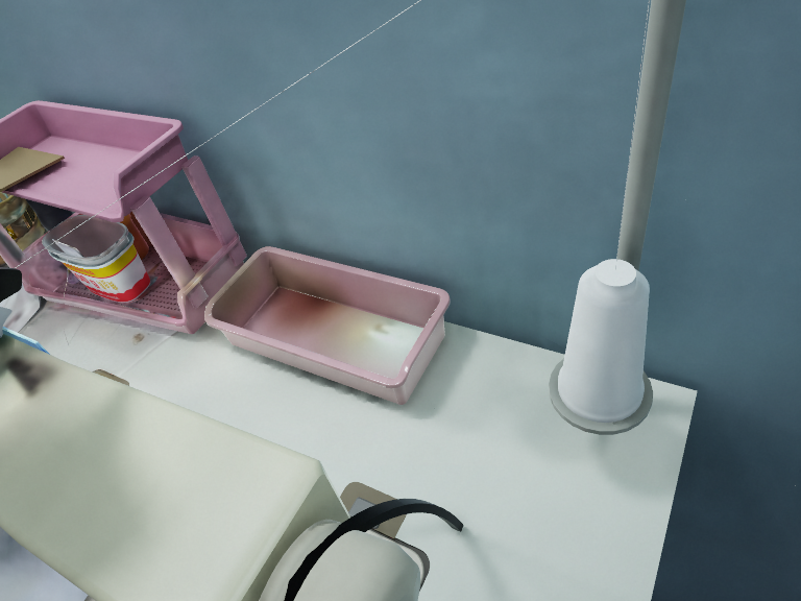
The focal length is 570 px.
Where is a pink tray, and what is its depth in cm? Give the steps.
Location: (349, 332)
Opposite edges: (307, 371), (345, 265)
Span in pixels = sqrt((345 - 307)**2 + (371 - 265)**2) = 113 px
Real span ~ 12.1 cm
Depth = focal length * real span / span in pixels = 570 * 12.1 / 113 = 61.0 cm
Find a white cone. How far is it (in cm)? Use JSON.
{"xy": [621, 295], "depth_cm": 34.8}
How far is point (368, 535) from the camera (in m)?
0.274
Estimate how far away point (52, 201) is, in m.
0.592
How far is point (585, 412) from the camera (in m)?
0.418
